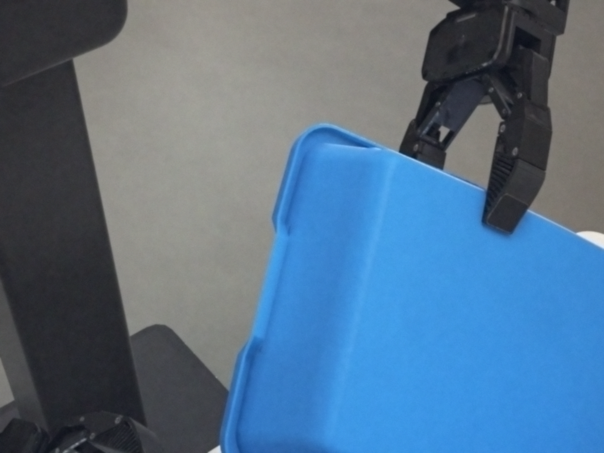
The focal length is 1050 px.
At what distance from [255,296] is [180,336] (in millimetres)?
199

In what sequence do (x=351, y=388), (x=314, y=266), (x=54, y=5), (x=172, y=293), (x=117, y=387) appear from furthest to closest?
(x=172, y=293) > (x=117, y=387) > (x=54, y=5) > (x=314, y=266) > (x=351, y=388)

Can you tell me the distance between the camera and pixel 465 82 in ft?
2.444

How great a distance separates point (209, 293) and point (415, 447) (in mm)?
1813

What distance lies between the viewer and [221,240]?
255.3 cm

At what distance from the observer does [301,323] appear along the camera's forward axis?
25.25 inches

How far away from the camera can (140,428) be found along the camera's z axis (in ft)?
2.408

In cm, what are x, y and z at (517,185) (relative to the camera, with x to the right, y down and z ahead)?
(13.7, -2.6, 66.9)

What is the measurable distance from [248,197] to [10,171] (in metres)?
1.494

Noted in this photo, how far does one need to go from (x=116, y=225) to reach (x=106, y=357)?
1.169m

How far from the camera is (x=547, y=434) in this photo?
0.697m

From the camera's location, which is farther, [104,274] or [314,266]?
[104,274]

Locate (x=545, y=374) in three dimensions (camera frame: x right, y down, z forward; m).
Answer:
(0.163, 0.099, 0.700)

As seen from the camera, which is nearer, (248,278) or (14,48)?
(14,48)

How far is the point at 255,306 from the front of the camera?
2393 mm

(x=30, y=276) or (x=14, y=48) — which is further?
(x=30, y=276)

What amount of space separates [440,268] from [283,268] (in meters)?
0.099

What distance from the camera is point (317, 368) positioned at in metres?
0.618

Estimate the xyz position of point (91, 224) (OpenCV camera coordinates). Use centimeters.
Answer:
(-26.3, -0.2, 130.8)

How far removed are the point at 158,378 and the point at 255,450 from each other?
1297 millimetres

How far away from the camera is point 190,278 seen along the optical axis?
246.2 centimetres

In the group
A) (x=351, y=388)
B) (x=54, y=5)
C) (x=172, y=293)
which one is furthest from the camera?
(x=172, y=293)

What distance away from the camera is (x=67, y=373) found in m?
1.431
